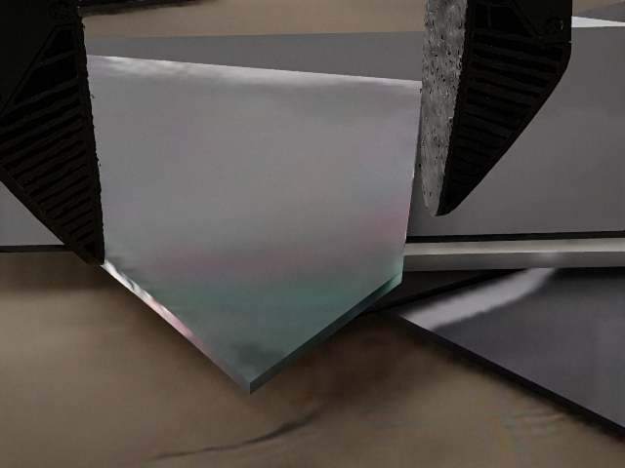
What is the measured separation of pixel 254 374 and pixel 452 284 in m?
0.072

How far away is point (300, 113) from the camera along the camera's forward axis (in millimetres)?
594

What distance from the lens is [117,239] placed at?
0.540m

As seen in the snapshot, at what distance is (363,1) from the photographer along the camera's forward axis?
69.3 centimetres

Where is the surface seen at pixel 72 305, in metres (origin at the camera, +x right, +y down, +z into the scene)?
(-0.059, 0.018, 0.546)

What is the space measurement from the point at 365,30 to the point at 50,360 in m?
0.192

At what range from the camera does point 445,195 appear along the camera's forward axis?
1.717ft

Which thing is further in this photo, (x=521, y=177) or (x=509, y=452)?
(x=521, y=177)

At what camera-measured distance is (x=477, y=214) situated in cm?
55.5

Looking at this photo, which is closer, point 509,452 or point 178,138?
point 509,452

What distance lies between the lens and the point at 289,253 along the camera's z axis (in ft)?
1.751

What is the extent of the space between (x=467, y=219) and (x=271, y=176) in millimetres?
52

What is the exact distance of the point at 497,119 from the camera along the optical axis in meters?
0.511

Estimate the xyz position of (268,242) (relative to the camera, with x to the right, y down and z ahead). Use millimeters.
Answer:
(-11, 2, 538)

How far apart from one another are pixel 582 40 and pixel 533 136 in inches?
2.38

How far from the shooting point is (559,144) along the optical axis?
586 mm

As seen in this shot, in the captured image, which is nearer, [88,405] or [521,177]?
[88,405]

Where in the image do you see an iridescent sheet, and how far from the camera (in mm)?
(272, 156), 574 mm
